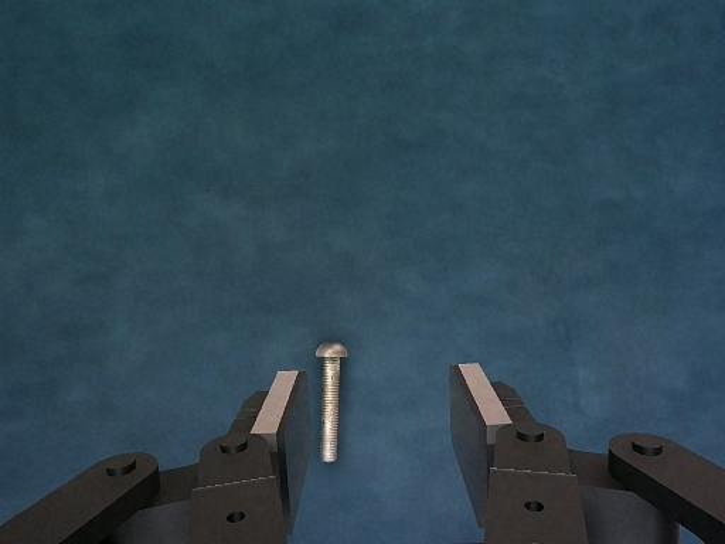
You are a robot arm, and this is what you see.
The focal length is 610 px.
What depth does the camera see the spot at (598, 412) at in m? A rough figure will do. Number only.
0.29
Please estimate how far the metal screw at (332, 383) lies from the spot at (598, 412). Use m. A rough figure will do. Number only.
0.13
How far is the spot at (639, 176) away from the spot at (283, 24) in m? A rough figure will do. Number only.
0.21
the metal screw at (332, 383) further than 0.4 metres from cam
Answer yes or no.
No
Work out how far the spot at (524, 442) is from the spot at (646, 146). Use m. A rough figure will do. Number only.
0.26
